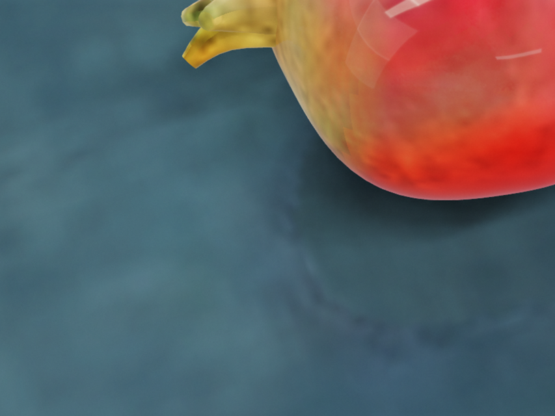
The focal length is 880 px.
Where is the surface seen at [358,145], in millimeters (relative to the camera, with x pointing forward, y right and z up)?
(166, 15, 12)

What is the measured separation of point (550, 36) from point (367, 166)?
0.143 ft

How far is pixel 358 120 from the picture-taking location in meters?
0.16

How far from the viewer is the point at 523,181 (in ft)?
0.54

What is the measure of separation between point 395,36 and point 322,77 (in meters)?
0.02

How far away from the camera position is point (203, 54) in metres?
0.18

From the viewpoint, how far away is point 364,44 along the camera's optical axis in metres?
0.15

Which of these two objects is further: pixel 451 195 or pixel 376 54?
pixel 451 195

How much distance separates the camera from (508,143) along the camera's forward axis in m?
0.15

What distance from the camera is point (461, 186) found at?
167 mm

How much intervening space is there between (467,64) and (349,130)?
0.091ft

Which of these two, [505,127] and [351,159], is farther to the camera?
[351,159]

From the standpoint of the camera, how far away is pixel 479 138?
15.3 cm

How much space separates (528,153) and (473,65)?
2.0cm

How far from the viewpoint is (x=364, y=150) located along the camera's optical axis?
0.17 meters

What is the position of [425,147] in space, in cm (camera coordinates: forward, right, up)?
(15.8, 2.7, 1.1)

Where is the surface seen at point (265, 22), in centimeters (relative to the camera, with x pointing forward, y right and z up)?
(17.5, -0.2, 3.7)

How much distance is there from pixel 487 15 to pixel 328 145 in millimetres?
47

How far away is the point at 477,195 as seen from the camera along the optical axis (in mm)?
172

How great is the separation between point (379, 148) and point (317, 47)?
0.02 metres
